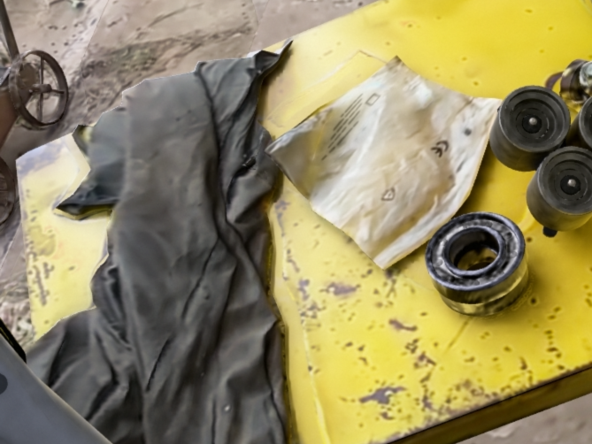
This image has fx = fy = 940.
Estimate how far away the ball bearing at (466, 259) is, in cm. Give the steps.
Physical size: about 5.3 cm
Endpoints: (427, 270), (525, 245)
Apparent size = sqrt((525 - 427)^2 + (270 - 245)^2) = 101 px
Distance from the camera = focal length * physical size / apparent size = 940 * 5.3 / 101 = 49.3 cm
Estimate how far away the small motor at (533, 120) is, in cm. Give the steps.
Physical size: about 4.6 cm
Endpoints: (496, 158), (559, 96)
Apparent size = sqrt((559 - 496)^2 + (158 - 96)^2) = 88 px
Distance from the camera = focal length * physical size / apparent size = 940 * 4.6 / 88 = 49.1 cm
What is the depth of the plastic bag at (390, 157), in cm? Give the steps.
Physical size: about 12.7 cm
Endpoints: (320, 215), (467, 95)
Apparent size = sqrt((467 - 320)^2 + (215 - 95)^2) = 190 px
Distance from the camera = focal length * physical size / apparent size = 940 * 12.7 / 190 = 62.8 cm
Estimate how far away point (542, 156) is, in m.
0.499
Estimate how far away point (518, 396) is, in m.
0.484
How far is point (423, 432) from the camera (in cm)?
48.8
